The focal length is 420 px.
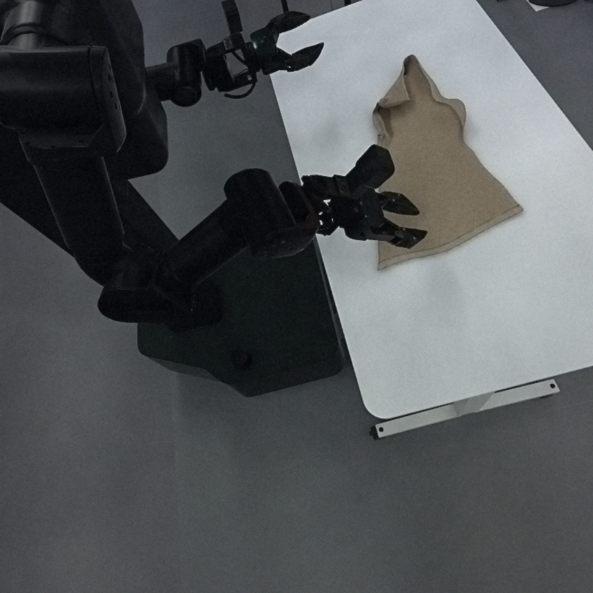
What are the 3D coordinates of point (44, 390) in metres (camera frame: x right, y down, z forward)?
(-1.106, 0.412, 1.831)

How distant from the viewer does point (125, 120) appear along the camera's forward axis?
68.1cm

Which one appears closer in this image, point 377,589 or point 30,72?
point 30,72

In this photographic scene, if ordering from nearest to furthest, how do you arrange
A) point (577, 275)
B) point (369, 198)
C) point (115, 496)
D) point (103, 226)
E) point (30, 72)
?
point (30, 72) < point (103, 226) < point (369, 198) < point (577, 275) < point (115, 496)

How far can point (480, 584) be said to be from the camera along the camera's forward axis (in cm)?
122.1

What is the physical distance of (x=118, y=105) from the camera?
520 mm

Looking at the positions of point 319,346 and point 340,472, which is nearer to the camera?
point 319,346

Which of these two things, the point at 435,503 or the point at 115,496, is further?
the point at 115,496

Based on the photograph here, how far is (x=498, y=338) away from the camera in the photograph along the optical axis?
0.747 metres

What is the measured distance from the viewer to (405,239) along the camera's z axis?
734mm

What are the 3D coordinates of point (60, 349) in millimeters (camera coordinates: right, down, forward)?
(-1079, 242, 1909)

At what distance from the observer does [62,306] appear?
79.50 inches

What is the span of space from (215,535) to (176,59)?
4.715ft

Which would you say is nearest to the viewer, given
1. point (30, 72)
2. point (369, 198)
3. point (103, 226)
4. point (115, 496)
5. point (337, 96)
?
point (30, 72)

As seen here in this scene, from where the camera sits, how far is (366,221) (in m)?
0.686

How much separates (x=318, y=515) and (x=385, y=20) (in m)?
1.543

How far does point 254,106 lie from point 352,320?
1.933 metres

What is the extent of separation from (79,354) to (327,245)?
4.806ft

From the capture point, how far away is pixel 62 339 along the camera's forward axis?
193.2 cm

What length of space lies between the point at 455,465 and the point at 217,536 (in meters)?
0.839

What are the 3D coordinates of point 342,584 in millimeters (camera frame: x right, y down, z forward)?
(142, 891, 1292)

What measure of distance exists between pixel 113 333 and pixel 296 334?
988 millimetres

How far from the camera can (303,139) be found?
106.6 centimetres
